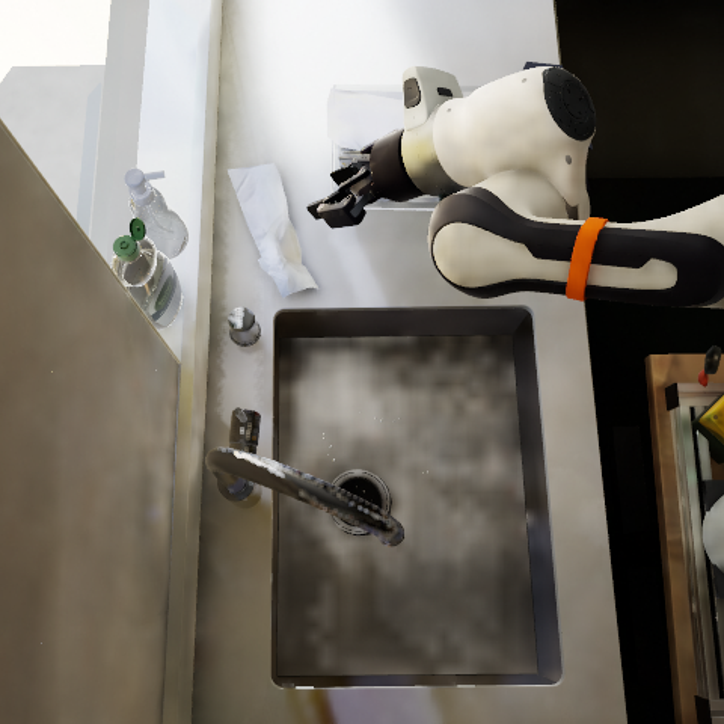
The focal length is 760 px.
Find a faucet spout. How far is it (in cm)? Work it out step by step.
Location: (231, 472)
Endpoints: (205, 460), (403, 528)
Size in the image = sqrt((403 - 205)**2 + (528 - 460)**2) = 209 px
True size ~ 22.5 cm
Distance from the camera = focal length * true size / size in the image = 760 * 22.5 / 209 = 81.8 cm
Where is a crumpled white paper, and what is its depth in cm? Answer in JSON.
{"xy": [270, 204], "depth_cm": 123.0}
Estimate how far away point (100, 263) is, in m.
0.72
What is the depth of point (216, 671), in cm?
107.0
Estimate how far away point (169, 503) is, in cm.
101.1
